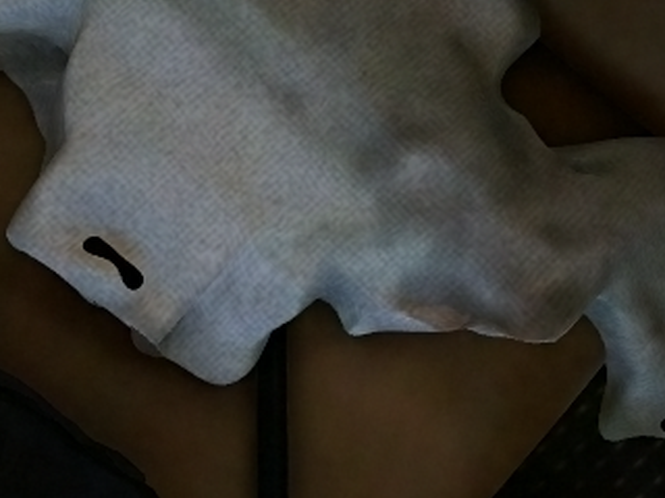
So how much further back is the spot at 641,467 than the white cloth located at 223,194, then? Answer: With the white cloth located at 223,194 set to zero depth, the spot at 641,467 sits at 43.0 cm.
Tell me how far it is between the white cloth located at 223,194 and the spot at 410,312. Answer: The 3D distance between the white cloth located at 223,194 and the spot at 410,312 comes to 6.9 cm.
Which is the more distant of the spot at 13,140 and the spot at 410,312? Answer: Of the pair the spot at 13,140 and the spot at 410,312, the one farther out is the spot at 13,140.
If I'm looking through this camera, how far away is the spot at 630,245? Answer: The range from the camera to the spot at 630,245 is 23.1 cm.
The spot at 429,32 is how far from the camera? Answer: In this image, the depth of the spot at 429,32 is roughly 23.8 cm.
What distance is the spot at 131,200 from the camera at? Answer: The spot at 131,200 has a depth from the camera of 21.3 cm.
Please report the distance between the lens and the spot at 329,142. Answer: Seen from the camera, the spot at 329,142 lies at a depth of 22.5 cm.
